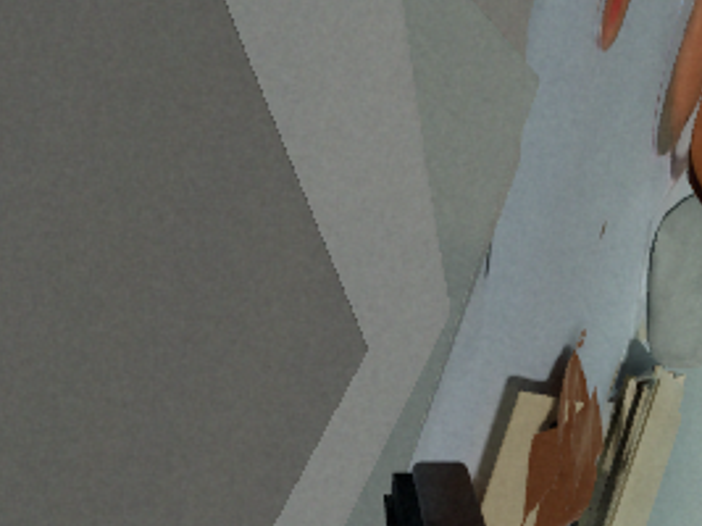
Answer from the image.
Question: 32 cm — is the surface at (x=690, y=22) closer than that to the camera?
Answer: no

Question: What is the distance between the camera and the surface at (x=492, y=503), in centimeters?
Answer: about 47.8 cm

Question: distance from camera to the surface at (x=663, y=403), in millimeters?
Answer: about 769 mm

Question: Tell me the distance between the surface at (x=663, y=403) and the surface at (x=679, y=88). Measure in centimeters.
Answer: about 25.0 cm

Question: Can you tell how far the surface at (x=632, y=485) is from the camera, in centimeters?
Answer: about 74.2 cm

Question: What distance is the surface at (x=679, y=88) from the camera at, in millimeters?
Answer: about 610 mm

